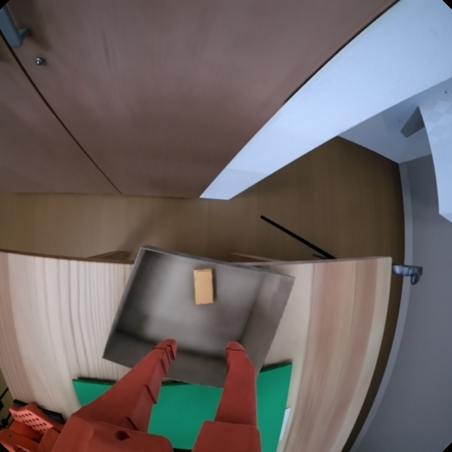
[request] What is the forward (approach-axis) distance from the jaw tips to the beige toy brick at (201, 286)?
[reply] ~78 millimetres.
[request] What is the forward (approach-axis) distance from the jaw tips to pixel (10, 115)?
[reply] ~117 millimetres.
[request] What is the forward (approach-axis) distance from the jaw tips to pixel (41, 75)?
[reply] ~74 millimetres.
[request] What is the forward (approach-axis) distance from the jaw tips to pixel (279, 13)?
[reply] ~46 millimetres.
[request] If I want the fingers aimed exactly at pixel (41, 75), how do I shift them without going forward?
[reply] 193 millimetres to the left, then 225 millimetres up.
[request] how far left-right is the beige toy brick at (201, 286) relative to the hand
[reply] 9 millimetres to the left.
